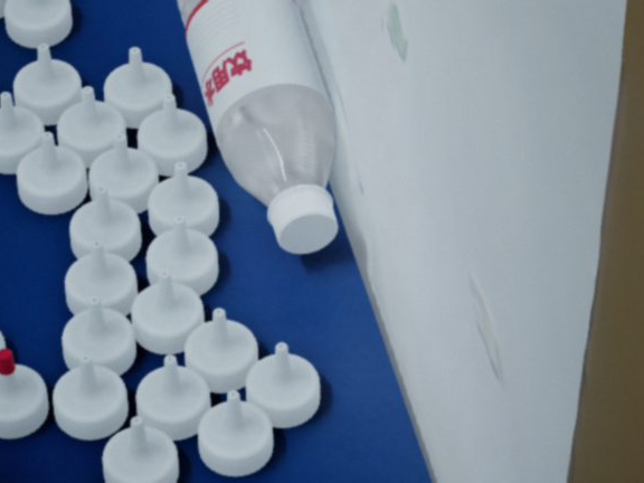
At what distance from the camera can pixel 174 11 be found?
62.52 inches

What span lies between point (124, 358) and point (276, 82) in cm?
15.1

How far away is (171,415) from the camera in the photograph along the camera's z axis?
1402mm

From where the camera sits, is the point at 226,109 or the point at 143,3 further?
the point at 143,3

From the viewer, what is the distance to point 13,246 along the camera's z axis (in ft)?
4.878

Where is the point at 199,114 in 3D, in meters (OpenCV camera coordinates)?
(-0.059, -0.061, 1.541)

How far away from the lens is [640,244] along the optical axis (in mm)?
1003

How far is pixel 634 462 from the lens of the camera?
41.45 inches

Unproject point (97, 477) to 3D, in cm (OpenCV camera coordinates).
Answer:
(-9.8, 10.4, 139.7)

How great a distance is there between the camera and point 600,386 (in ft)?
3.549

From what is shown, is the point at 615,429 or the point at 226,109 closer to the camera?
the point at 615,429

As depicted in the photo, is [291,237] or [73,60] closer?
[291,237]

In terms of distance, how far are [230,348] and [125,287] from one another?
6.2 cm

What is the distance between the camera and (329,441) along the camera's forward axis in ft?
4.625

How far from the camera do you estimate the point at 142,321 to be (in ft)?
4.716

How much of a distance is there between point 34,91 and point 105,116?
0.130 feet

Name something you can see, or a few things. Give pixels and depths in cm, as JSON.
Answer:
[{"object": "red-tipped white cap", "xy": [15, 406], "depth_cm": 140.5}, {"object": "white spout cap", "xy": [91, 391], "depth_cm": 140.4}, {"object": "bare cap", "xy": [164, 140], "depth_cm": 150.9}]

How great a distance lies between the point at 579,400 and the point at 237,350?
33.5 centimetres
